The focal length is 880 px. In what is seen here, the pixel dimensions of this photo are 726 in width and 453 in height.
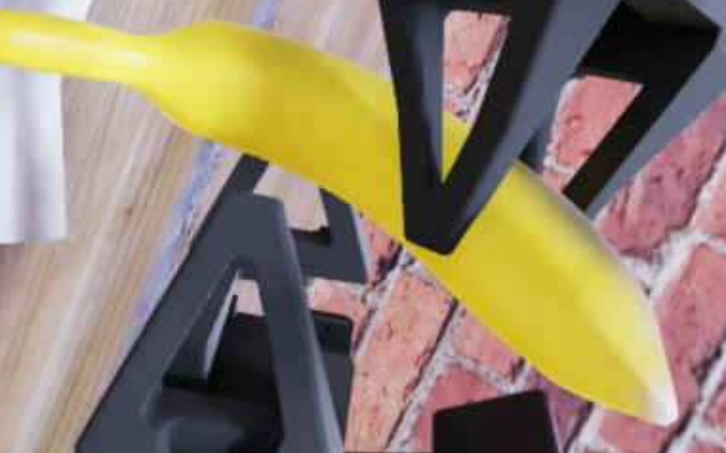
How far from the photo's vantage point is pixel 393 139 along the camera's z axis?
0.228m

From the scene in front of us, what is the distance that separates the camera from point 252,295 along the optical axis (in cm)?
73.9

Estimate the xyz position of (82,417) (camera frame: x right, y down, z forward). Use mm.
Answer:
(-181, 123, 586)

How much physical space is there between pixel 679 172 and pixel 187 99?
22.64 inches

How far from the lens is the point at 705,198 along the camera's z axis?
0.710 m

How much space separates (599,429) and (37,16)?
0.651 metres

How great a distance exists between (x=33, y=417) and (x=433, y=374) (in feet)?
1.213

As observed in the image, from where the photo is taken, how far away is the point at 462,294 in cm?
20.7

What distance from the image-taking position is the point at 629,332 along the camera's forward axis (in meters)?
0.178

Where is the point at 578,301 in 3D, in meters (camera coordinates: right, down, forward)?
(0.044, 0.015, 0.182)

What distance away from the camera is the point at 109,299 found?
1.794 ft

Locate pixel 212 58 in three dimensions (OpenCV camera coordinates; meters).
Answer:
(-0.039, -0.044, 0.225)

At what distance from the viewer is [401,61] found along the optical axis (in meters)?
0.216

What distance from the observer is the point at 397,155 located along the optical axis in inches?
8.91

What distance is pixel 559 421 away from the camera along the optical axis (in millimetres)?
762
